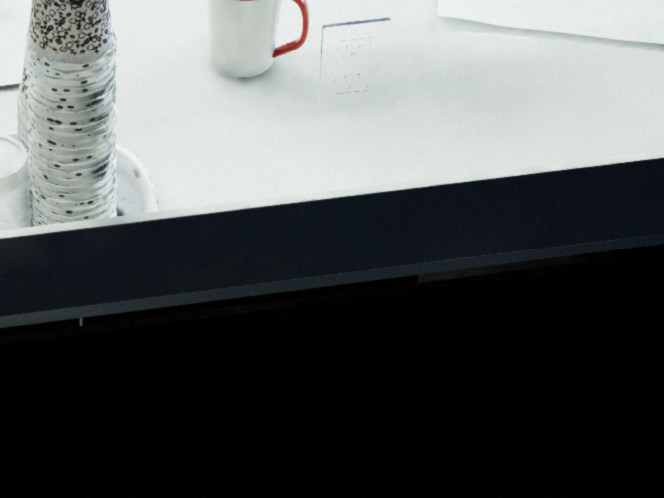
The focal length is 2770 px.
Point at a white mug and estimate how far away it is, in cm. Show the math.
Location: (248, 13)
Edges: (206, 16), (309, 16)
Apparent size = 309 - 206 = 103 px
True size ≈ 11.4 cm
Distance = focal length · true size / apparent size = 2770 · 11.4 / 103 = 306.6 cm
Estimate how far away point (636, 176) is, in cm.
285.8
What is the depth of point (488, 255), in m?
2.89
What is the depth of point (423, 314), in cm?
292.3
